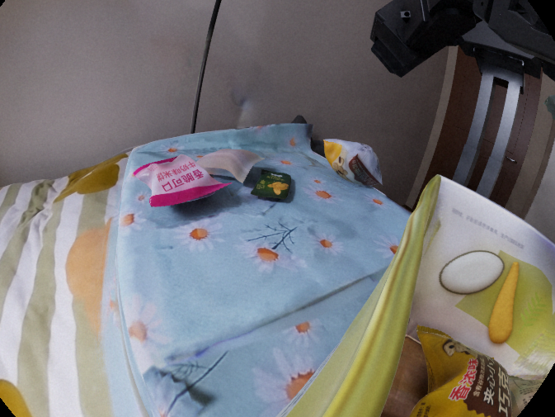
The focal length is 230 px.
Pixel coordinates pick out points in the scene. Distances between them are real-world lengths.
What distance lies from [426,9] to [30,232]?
2.862ft

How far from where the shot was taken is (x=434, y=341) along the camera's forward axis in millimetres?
107

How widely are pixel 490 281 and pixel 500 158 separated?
0.63 meters

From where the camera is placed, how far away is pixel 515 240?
94 mm

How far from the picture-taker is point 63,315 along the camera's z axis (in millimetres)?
224

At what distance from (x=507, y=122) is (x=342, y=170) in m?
0.58

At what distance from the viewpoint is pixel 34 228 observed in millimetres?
347

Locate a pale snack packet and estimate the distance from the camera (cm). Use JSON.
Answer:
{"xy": [223, 163], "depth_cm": 32.7}

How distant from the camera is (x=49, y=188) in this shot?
0.47 m

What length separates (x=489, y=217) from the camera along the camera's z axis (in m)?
0.11

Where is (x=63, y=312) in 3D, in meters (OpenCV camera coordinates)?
(-0.350, 0.178, 0.228)

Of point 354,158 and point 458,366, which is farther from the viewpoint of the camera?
point 354,158

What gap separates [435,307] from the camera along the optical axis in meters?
0.14

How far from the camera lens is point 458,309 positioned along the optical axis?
0.409ft

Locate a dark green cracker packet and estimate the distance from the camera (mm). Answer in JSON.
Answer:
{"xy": [272, 181], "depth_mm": 348}

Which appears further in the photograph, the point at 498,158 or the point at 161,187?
the point at 498,158

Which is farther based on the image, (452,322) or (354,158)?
(354,158)

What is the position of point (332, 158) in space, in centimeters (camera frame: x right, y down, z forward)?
(10.5, -9.4, 41.5)

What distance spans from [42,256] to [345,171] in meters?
0.67
